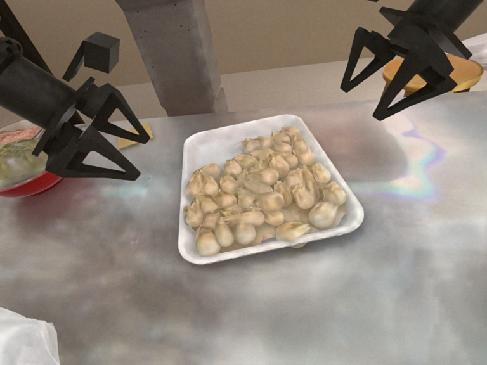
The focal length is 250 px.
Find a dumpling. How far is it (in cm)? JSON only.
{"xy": [244, 236], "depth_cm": 31.0}
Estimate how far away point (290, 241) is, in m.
0.307
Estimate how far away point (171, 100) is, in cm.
79.3
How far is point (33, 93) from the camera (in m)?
0.252
